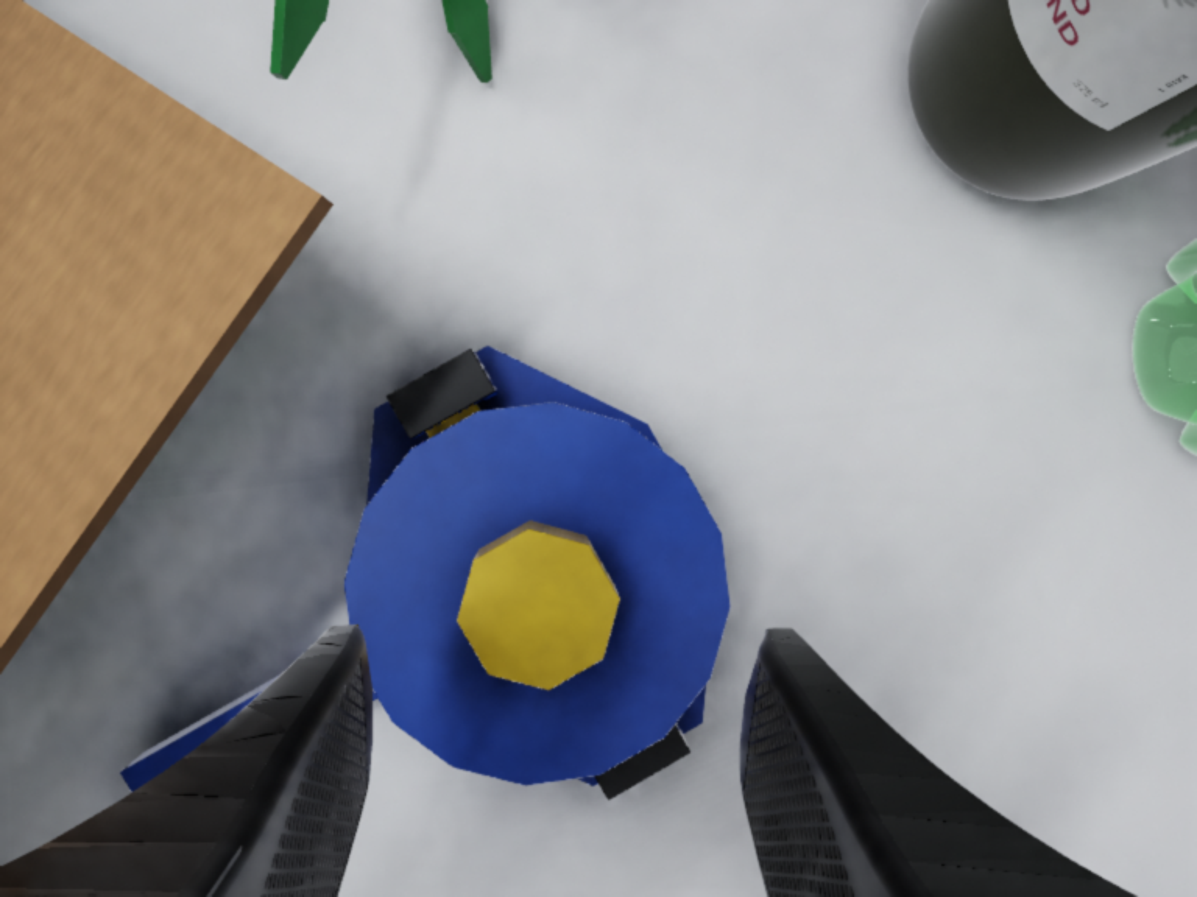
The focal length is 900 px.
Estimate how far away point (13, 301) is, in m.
0.14
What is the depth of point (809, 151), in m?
0.21
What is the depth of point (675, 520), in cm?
16.7
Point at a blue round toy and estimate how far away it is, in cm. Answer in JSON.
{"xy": [487, 636], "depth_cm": 15.2}
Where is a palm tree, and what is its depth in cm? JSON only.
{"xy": [290, 39], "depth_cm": 15.0}
